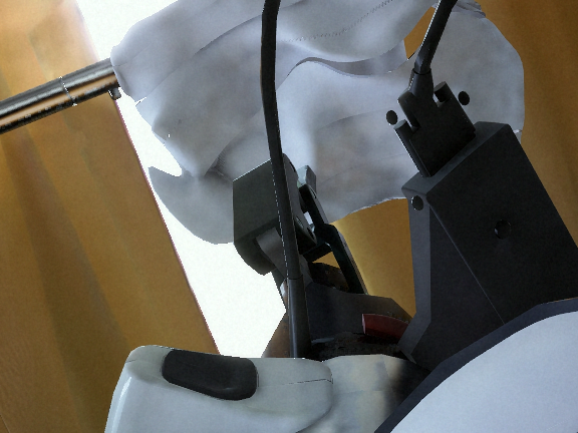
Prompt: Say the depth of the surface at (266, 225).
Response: Roughly 38.1 cm.

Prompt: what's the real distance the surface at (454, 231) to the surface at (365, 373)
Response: Roughly 5.5 cm.

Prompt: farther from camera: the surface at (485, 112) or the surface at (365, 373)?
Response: The surface at (485, 112).

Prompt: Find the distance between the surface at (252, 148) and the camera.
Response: Roughly 65.0 cm.

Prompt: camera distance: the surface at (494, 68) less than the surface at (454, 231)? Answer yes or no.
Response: No.

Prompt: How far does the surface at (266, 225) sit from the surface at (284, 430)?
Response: Roughly 10.6 cm.

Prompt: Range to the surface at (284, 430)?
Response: Roughly 29.5 cm.

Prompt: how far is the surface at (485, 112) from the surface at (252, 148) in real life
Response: Roughly 15.6 cm.

